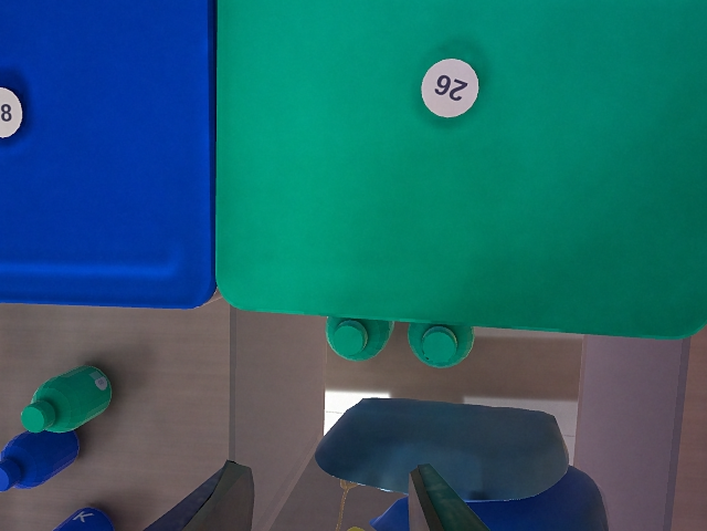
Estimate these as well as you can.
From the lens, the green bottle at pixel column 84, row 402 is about 278 mm away.
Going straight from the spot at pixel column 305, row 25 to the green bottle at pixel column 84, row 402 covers 213 mm.
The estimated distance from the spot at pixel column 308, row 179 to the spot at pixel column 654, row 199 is 80 mm.
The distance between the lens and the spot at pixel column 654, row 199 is 135 mm.
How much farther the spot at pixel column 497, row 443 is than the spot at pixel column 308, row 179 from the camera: 60 mm.
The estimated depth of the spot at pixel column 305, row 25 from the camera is 145 mm.
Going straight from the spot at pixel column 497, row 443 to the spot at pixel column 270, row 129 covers 133 mm.
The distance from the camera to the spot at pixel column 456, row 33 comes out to 139 mm.
